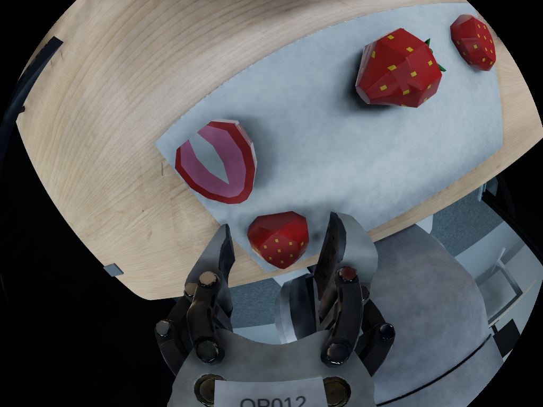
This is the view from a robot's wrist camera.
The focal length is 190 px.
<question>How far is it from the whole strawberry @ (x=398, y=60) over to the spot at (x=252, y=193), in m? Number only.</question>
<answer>0.107</answer>
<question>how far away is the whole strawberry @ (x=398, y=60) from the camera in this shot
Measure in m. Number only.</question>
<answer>0.049</answer>
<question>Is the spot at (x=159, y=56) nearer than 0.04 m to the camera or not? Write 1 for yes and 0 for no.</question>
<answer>0</answer>
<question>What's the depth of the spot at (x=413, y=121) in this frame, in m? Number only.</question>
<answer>0.091</answer>
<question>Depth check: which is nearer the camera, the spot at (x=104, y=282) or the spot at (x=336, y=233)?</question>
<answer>spot at (x=336, y=233)</answer>
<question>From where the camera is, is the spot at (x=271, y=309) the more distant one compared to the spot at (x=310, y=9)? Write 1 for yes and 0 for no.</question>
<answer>1</answer>
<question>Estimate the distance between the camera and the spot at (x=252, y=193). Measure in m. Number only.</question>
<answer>0.122</answer>
